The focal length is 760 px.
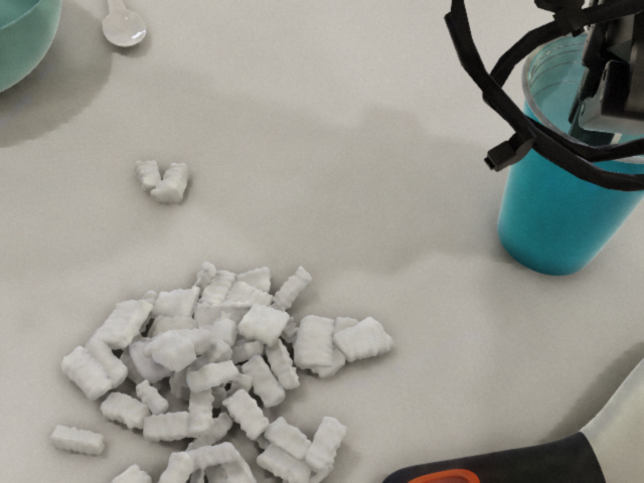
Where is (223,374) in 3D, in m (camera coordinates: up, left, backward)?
(-0.064, 0.047, -0.365)

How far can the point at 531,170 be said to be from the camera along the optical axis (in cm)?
40.0

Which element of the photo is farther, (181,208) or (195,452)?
(181,208)

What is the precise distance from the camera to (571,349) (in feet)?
1.395

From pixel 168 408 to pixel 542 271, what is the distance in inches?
9.01

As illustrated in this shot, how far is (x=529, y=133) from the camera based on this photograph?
0.205 meters

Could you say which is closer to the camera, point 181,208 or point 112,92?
point 181,208

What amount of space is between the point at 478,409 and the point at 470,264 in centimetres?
9.4

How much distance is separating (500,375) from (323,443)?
0.112 metres

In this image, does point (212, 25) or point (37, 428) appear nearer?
point (37, 428)

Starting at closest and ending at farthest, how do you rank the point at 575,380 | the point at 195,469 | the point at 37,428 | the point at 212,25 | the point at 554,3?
the point at 554,3 < the point at 195,469 < the point at 37,428 < the point at 575,380 < the point at 212,25

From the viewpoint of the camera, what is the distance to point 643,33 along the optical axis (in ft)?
0.949

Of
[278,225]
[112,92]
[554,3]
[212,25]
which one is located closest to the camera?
[554,3]

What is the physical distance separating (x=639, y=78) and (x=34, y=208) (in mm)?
340

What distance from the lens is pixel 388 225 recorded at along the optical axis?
47.0 centimetres

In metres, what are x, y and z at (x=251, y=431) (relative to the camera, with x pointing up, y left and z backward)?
(-0.091, 0.034, -0.367)

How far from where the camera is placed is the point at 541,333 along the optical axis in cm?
43.0

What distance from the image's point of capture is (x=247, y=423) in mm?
368

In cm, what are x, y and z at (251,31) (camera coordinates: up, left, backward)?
(15.8, 5.3, -57.4)

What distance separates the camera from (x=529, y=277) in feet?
1.488

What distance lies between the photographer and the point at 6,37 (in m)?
0.456

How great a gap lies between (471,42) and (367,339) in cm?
21.9

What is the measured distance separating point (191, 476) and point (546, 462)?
0.164 metres
